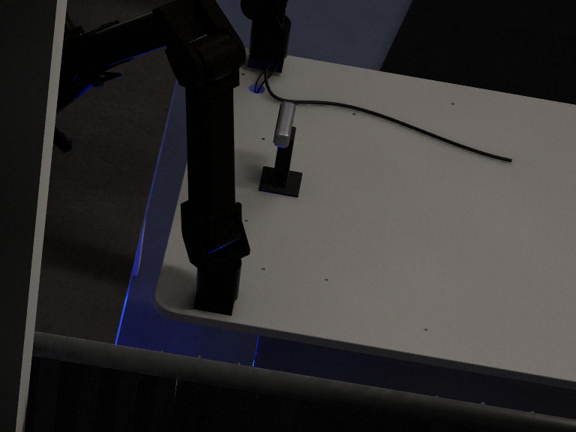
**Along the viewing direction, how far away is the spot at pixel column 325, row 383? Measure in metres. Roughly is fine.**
About 2.8 meters.

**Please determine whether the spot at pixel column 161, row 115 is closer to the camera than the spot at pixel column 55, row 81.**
No.

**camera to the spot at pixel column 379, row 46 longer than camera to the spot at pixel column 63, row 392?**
Yes.

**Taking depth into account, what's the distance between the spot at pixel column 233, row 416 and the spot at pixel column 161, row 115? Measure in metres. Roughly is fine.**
About 1.6 meters.

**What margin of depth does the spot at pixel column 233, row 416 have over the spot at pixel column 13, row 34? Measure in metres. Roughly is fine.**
About 0.4 meters.

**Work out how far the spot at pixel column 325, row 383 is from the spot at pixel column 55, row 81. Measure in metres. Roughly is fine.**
About 0.4 meters.

